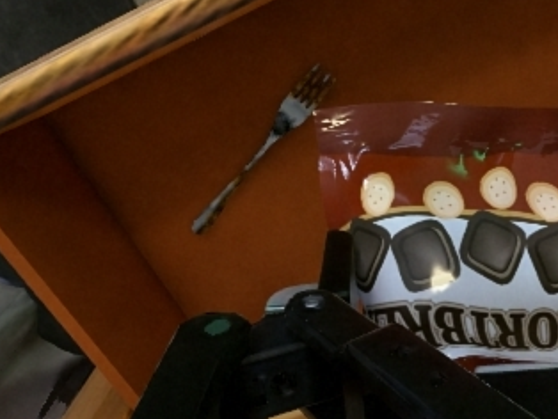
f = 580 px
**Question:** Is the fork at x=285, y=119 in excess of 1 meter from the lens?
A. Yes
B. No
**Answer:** B.

